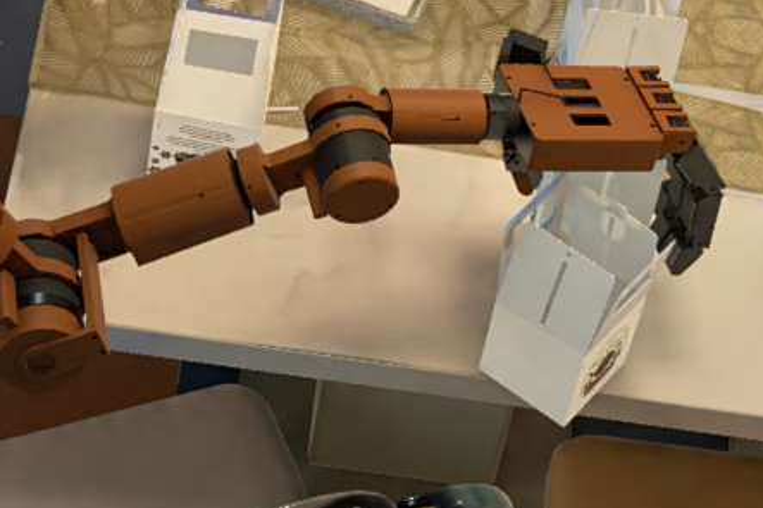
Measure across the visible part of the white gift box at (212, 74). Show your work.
Actual span: about 10.3 cm
Opposite edges: (165, 66), (270, 84)
Span in pixels = sqrt((270 - 165)^2 + (84 - 66)^2) = 107 px
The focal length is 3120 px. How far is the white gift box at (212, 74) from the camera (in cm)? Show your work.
Distance = focal length * actual span / span in pixels = 3120 * 10.3 / 107 = 300.3 cm
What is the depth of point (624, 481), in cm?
318.1
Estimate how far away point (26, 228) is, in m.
2.687
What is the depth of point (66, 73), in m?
3.085
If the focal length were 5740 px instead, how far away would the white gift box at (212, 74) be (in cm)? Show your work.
Distance = focal length * actual span / span in pixels = 5740 * 10.3 / 107 = 552.5 cm
